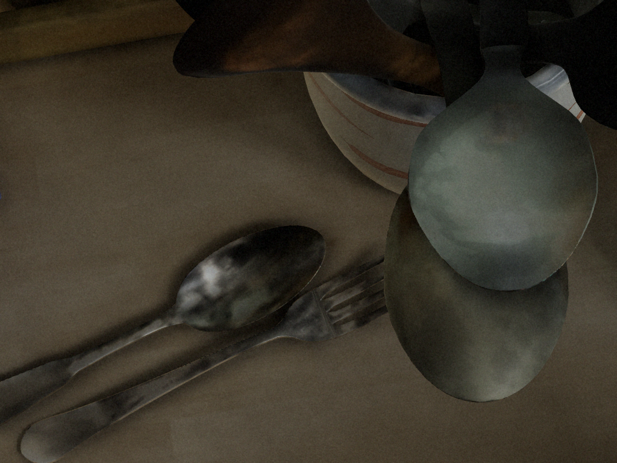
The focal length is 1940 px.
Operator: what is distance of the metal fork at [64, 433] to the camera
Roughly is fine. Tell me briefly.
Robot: Roughly 89 centimeters from the viewpoint.
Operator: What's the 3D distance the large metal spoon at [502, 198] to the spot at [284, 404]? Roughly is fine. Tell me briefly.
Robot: About 25 centimeters apart.
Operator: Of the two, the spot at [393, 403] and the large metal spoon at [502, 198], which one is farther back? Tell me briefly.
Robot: Looks like the spot at [393, 403].
